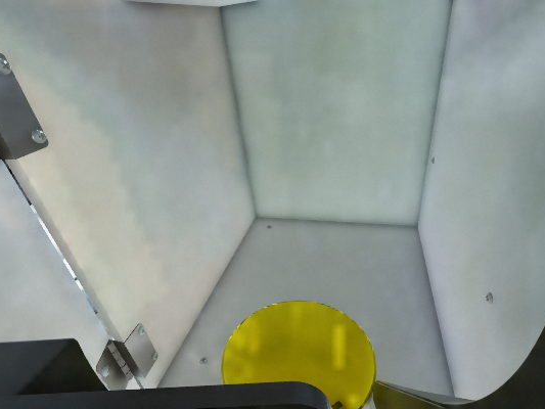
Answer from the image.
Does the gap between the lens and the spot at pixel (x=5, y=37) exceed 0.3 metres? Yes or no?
no

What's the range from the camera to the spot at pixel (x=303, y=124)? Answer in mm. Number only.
379

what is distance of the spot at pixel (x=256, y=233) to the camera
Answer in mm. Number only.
438

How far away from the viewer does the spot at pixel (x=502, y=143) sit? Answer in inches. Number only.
6.5

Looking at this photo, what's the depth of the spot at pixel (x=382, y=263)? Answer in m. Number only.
0.356

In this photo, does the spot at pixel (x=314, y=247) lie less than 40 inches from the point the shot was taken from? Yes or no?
yes

